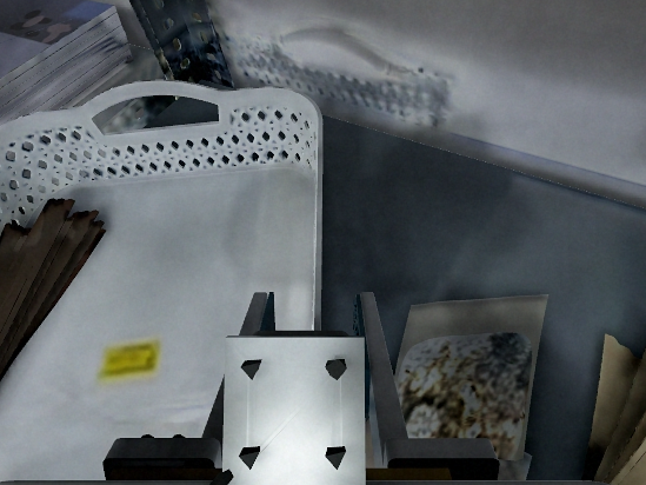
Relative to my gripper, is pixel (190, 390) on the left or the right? Left
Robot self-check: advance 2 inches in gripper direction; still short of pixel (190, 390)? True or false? False
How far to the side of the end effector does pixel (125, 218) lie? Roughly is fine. 0.15 meters to the left
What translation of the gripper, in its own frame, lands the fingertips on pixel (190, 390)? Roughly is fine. 0.07 meters to the left; 0.07 meters down; 0.03 meters forward
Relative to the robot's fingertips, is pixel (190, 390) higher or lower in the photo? Lower
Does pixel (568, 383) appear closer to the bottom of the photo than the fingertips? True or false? True
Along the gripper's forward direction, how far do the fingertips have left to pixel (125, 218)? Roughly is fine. 0.15 meters
